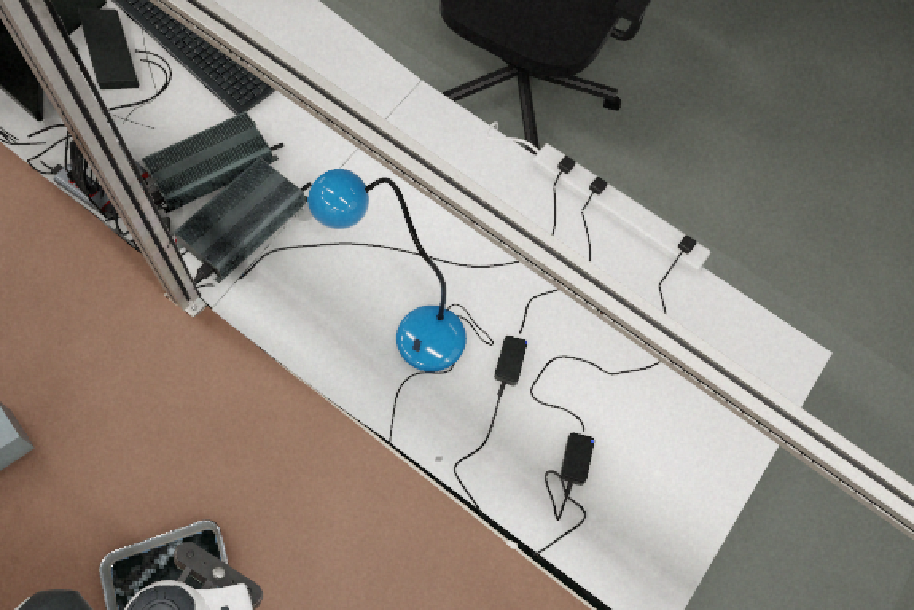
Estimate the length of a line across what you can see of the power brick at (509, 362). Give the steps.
Real size: about 9.2 cm
Opposite edges: (505, 382), (516, 337)
Apparent size = sqrt((516 - 505)^2 + (382 - 337)^2) = 46 px
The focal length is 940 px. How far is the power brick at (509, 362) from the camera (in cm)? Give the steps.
Depth = focal length * real size / apparent size = 940 * 9.2 / 46 = 188.0 cm
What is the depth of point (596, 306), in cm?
67.8
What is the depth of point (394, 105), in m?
2.12
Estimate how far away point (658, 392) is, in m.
1.87
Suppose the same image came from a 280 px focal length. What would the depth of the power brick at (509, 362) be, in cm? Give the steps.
Depth = focal length * real size / apparent size = 280 * 9.2 / 46 = 56.0 cm
